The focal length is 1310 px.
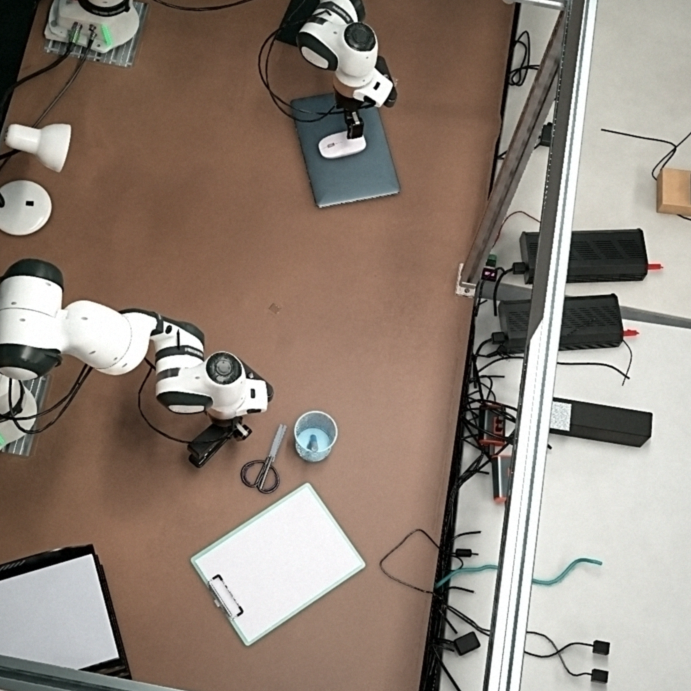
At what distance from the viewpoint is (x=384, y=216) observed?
3175 millimetres

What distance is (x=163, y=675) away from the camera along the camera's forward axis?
2.75m

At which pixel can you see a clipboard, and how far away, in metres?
(318, 557), 2.855 metres

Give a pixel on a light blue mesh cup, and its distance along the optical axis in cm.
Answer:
[300,445], 284.6 cm

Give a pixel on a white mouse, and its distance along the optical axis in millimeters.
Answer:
[325,145], 3194 millimeters

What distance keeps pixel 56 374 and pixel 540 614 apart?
47.34 inches

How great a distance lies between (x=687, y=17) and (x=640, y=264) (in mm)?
779

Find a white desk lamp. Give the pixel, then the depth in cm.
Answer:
[22,214], 307.9 cm

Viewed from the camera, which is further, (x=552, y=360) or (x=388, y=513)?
(x=388, y=513)

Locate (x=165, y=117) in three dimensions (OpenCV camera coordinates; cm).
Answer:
(-44.4, -56.5, 323.0)

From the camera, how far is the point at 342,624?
9.232 ft

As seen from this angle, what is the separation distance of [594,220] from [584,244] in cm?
12.4

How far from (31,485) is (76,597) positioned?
1.272ft

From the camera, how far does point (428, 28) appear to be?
3381mm

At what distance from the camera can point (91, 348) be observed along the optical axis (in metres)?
2.31

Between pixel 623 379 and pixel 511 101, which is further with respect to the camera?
pixel 511 101

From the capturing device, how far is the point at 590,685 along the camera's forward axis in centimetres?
281.6

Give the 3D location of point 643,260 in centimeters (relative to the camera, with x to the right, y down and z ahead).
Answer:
(70.7, -20.0, 312.6)

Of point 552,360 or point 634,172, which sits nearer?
point 552,360

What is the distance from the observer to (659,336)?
312.5cm

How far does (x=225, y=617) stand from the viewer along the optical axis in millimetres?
2799

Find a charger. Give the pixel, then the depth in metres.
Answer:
(620, 258), 3.124 metres

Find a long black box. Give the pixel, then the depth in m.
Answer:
[632, 432], 2.940 m
